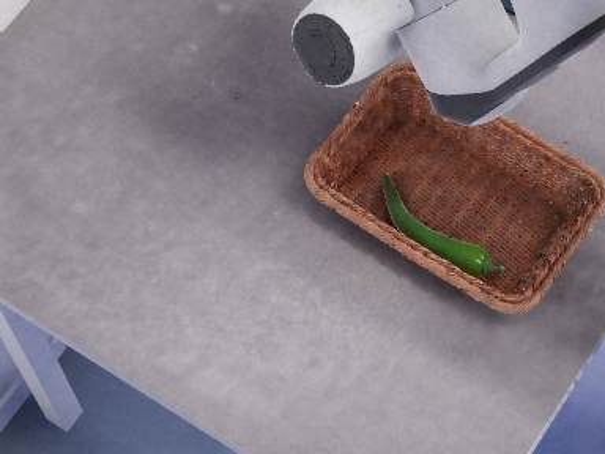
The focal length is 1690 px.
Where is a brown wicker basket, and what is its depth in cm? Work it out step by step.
Position in the image: (582, 212)
Edge pixels: (343, 118), (571, 256)
Apparent size = √((571 − 343)² + (256 − 118)²) = 267 px
Real size ≈ 29.1 cm
Distance = focal length × real size / apparent size = 1690 × 29.1 / 267 = 184.2 cm
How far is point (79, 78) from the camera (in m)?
1.929
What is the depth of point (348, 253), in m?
1.833
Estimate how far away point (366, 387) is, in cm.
176.6
